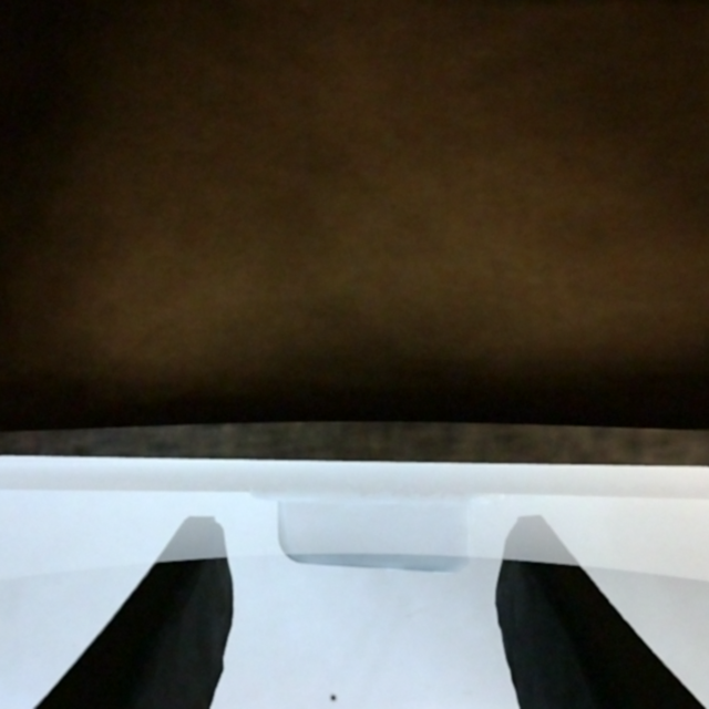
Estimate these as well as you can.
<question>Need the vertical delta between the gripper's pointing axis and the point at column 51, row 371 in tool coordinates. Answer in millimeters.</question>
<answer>26 millimetres up</answer>
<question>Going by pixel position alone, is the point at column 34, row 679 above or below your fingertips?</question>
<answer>below</answer>
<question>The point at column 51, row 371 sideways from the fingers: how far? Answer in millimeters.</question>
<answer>62 millimetres left</answer>
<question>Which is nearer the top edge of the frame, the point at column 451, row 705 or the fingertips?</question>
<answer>the fingertips</answer>
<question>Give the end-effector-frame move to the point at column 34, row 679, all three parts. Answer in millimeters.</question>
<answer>166 millimetres left, then 193 millimetres down, then 83 millimetres forward</answer>
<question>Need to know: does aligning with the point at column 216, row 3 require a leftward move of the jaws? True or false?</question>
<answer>true</answer>
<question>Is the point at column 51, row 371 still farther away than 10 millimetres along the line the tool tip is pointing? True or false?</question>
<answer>true</answer>
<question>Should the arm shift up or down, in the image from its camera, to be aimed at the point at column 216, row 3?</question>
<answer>up</answer>
